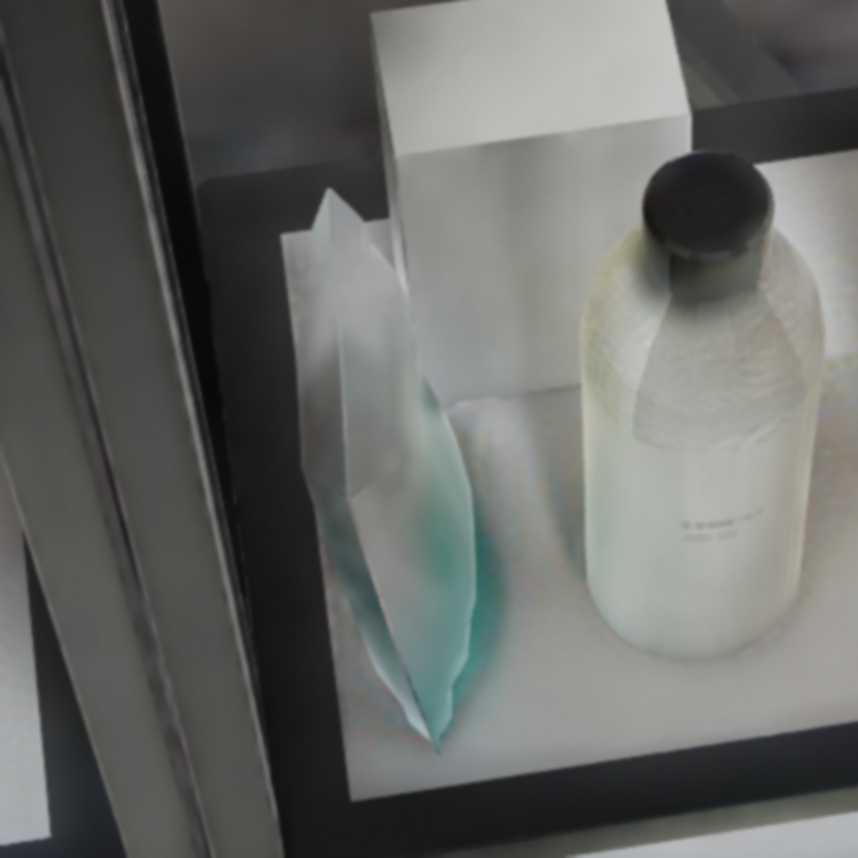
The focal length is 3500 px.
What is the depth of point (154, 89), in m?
1.302
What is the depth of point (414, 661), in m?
1.224
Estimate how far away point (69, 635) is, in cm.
107.3
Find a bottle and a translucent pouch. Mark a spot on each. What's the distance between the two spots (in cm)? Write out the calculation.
Bottle: at (663, 537), depth ≈ 121.9 cm
Translucent pouch: at (364, 486), depth ≈ 112.0 cm
Offset across the image ≈ 10.0 cm
Depth offset = 121.9 - 112.0 = 9.9 cm
Straight-line distance = √(offset across the image² + depth offset²) = √(10.0² + 9.9²) = 14.1 cm
